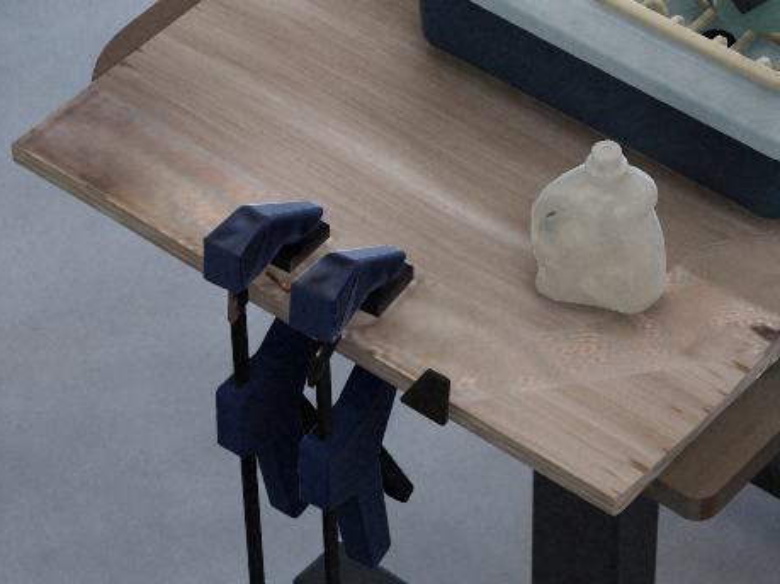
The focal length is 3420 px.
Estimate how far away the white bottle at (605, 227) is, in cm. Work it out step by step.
Real size: about 6.0 cm
Endpoints: (532, 232), (659, 224)
Apparent size = sqrt((659 - 532)^2 + (232 - 224)^2) = 127 px
Distance = focal length * real size / apparent size = 3420 * 6.0 / 127 = 161.6 cm
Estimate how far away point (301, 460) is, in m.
1.660
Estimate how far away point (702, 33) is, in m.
1.723
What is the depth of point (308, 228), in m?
1.653
